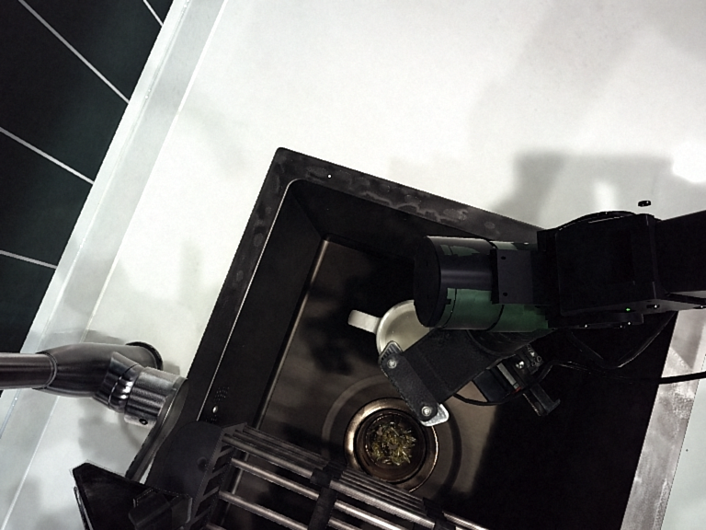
Kindly provide the distance between the drain basket at column 203, row 438 and pixel column 266, row 93. (Unit: m) Number only.
Answer: 0.323
If you stretched a string from pixel column 342, row 437 straight to pixel column 698, row 391, how long would it be (m)? Number only.
Answer: 0.388
checking depth order, pixel column 342, row 437 or the drain basket at column 203, row 438 nearer the camera?
Answer: drain basket at column 203, row 438
From this vantage point, how far off is pixel column 190, row 467 (m)? Number only.
Answer: 0.468
Checking: how far is pixel column 74, row 229 from my camera right now (m)? Number only.
Answer: 0.463
I need to know if pixel column 577, row 38 is closer than 0.4 m to the camera. (yes/no)
Answer: No.
which one is more distant pixel column 266, row 93 or pixel column 698, row 391
Answer: pixel column 266, row 93
